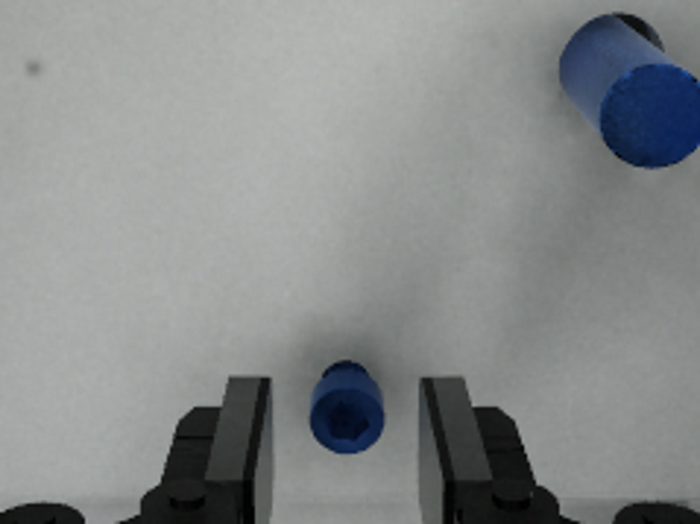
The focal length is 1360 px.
Query: How far away does the small blue cylinder seen at (344, 425) sit from the point where this was shot? Reply in plain English.
Result: Estimated at 240 millimetres.
Query: The blue short rod seen at (634, 118) is how far from the camera? Reply in plain English.
Result: The blue short rod seen at (634, 118) sits about 194 millimetres away.
Query: Checking: how far is point (224, 235) from my camera right now? Reply in plain English.
Result: Estimated at 238 millimetres.
Query: does point (379, 168) sit further than 90 millimetres away from the lens
Return a boolean.
Result: true
